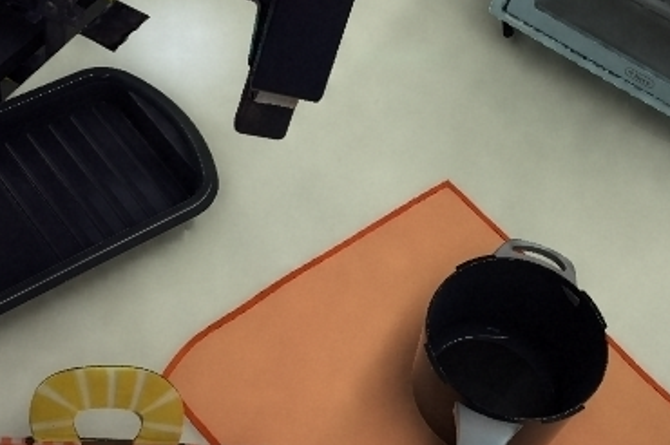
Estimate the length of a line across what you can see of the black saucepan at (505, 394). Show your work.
Physical size ≈ 11.1 cm
Edge pixels: (425, 320), (554, 439)
Size in the image = sqrt((554 - 425)^2 + (439 - 320)^2) = 176 px
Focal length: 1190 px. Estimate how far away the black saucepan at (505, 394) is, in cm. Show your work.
Distance from the camera = focal length * physical size / size in the image = 1190 * 11.1 / 176 = 75.1 cm
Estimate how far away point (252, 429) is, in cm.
75.5
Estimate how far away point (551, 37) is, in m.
0.976
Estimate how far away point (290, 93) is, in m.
0.442
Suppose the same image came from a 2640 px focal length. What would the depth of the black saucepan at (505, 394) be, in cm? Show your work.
Distance from the camera = focal length * physical size / size in the image = 2640 * 11.1 / 176 = 166.5 cm
